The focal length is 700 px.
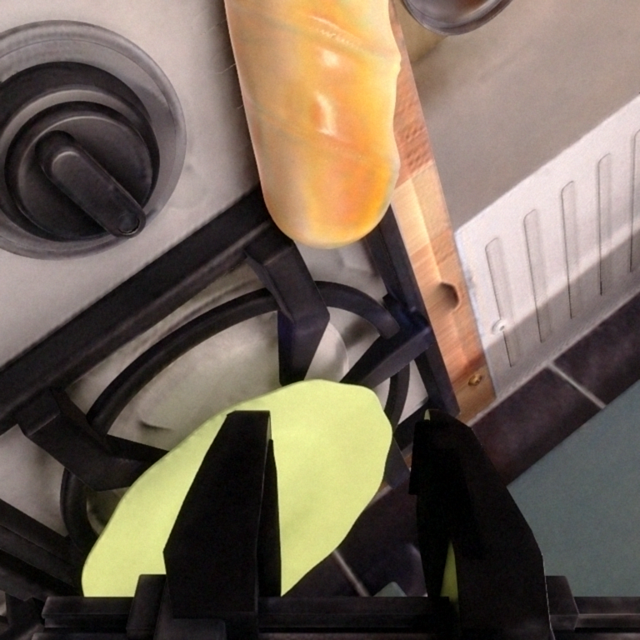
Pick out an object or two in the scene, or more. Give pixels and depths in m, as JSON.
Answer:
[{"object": "stove knob", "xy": [76, 185], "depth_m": 0.123}, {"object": "bread", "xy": [347, 92], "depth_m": 0.135}]

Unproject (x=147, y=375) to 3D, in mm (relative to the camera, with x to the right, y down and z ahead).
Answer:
(-42, 13, 169)

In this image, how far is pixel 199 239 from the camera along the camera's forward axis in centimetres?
16.8

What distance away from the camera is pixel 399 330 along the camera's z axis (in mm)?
213

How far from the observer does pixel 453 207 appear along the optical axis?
248 millimetres

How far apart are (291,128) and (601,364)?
9.23 inches

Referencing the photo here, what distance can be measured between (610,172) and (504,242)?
5.2cm

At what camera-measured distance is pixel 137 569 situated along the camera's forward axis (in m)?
0.19

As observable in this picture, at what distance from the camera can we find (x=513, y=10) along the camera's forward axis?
0.31 metres

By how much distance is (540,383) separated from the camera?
324mm

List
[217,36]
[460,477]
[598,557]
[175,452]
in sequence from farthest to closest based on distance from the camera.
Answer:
[598,557], [175,452], [217,36], [460,477]

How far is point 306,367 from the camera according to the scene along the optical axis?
0.19m

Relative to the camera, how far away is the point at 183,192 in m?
0.16

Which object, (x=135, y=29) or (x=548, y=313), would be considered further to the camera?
(x=548, y=313)

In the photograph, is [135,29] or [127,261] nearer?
[135,29]

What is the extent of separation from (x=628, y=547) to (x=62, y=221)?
208 mm

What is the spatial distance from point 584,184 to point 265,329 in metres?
0.14

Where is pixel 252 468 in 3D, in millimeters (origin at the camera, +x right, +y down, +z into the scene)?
(-12, 26, 122)
